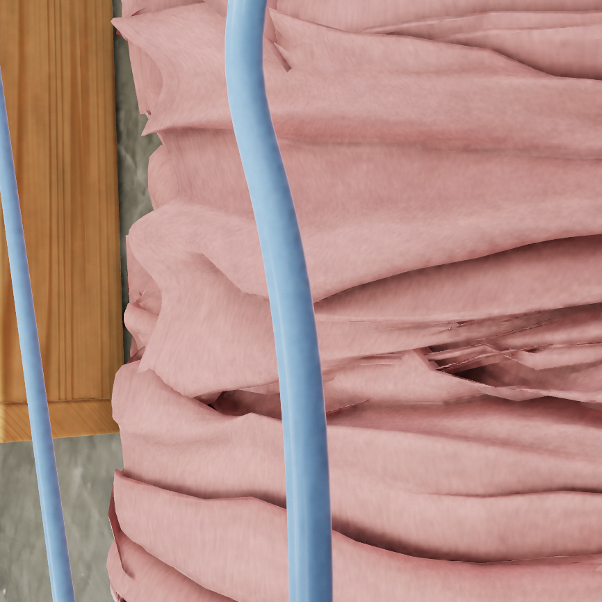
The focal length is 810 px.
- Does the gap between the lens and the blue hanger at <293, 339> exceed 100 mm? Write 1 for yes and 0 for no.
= 0
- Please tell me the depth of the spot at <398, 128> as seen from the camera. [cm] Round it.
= 22
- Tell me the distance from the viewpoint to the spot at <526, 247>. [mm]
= 205
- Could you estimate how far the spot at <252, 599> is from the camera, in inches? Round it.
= 9
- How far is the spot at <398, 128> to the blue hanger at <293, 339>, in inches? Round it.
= 6
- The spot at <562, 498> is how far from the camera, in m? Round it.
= 0.18
